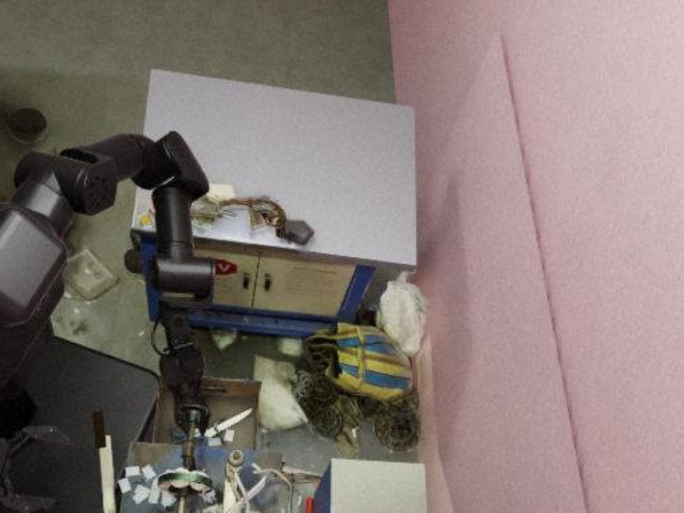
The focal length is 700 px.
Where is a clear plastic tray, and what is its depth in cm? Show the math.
Position in the image: (82, 271)
Opposite edges: (73, 289), (101, 261)
Size in pixels = sqrt((101 - 73)^2 + (289 - 261)^2) = 40 px
Physical size: about 14.0 cm
Distance from the camera = focal length * physical size / size in pixels = 700 * 14.0 / 40 = 245.0 cm
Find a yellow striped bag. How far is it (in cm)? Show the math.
Position in the image: (355, 373)
Opposite edges: (308, 347), (412, 372)
Size in pixels = sqrt((412 - 308)^2 + (372 - 347)^2) = 107 px
Physical size: about 36.2 cm
Distance from the camera = focal length * physical size / size in pixels = 700 * 36.2 / 107 = 236.8 cm
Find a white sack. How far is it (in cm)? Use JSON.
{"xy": [408, 298], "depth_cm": 222.8}
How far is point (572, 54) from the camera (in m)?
1.452
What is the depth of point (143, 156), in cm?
140.0
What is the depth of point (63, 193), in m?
1.174
